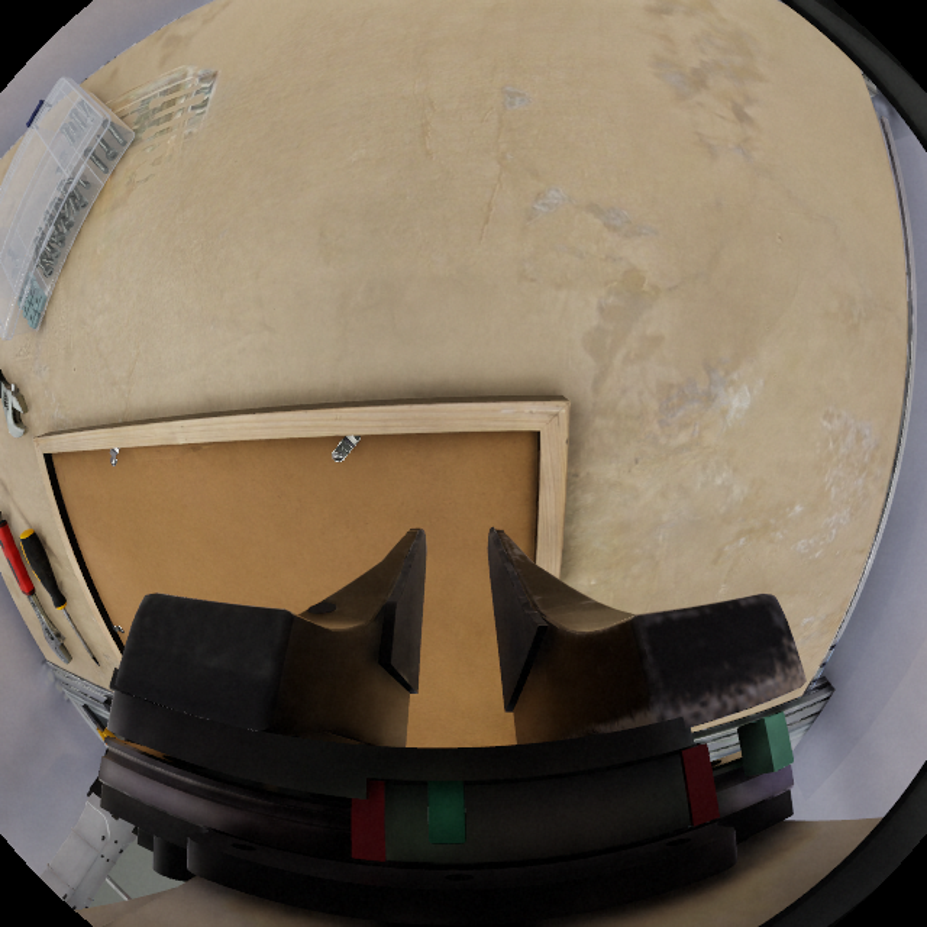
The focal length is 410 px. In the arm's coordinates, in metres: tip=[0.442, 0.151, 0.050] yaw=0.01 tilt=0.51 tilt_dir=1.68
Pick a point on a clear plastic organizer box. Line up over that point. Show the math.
Clear plastic organizer box: pixel (31, 296)
Where the gripper would land: (464, 459)
Gap right in the picture ≈ -0.349 m
Gap up in the picture ≈ 0.147 m
Picture right, in the arm's axes = (cos(yaw), sin(yaw)) = (cos(0.01), sin(0.01)) = (1.000, 0.010)
Picture up, in the arm's axes = (-sin(yaw), cos(yaw)) = (-0.010, 1.000)
Move = gap right * picture right + gap up * picture up = -0.349 * (1.000, 0.010) + 0.147 * (-0.010, 1.000) = (-0.350, 0.144) m
Goal = tip + move = (0.442, 0.151) + (-0.350, 0.144) = (0.092, 0.295) m
Distance to move = sqrt((-0.350)^2 + 0.144^2) = 0.378 m
Lined up before the move (within 0.02 m)? 0.378 >= 0.02, so no
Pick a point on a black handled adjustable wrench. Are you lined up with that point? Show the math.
Black handled adjustable wrench: pixel (12, 400)
Where the gripper would land: (464, 459)
Gap right in the picture ≈ -0.437 m
Gap up in the picture ≈ 0.065 m
Picture right, in the arm's axes = (cos(yaw), sin(yaw)) = (cos(0.01), sin(0.01)) = (1.000, 0.010)
Picture up, in the arm's axes = (-sin(yaw), cos(yaw)) = (-0.010, 1.000)
Move = gap right * picture right + gap up * picture up = -0.437 * (1.000, 0.010) + 0.065 * (-0.010, 1.000) = (-0.438, 0.061) m
Goal = tip + move = (0.442, 0.151) + (-0.438, 0.061) = (0.004, 0.212) m
Distance to move = sqrt((-0.438)^2 + 0.061^2) = 0.442 m
Lined up (within 0.02 m)? 0.442 >= 0.02, so no
